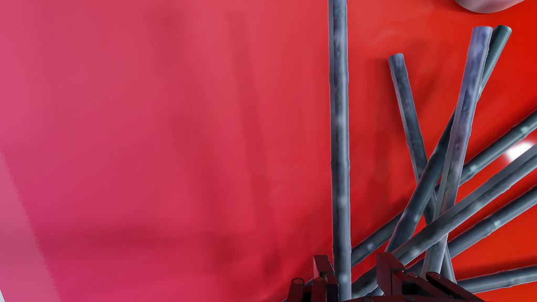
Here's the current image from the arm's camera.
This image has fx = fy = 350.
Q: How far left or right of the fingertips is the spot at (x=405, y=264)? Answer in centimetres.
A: 4.3 centimetres to the right
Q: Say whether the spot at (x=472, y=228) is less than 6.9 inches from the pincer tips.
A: yep
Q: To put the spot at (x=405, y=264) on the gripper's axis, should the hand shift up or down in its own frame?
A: down
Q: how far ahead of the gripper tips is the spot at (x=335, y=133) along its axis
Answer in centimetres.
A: 2.7 centimetres
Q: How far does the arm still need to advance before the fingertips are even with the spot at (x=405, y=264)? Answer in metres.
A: 0.037 metres
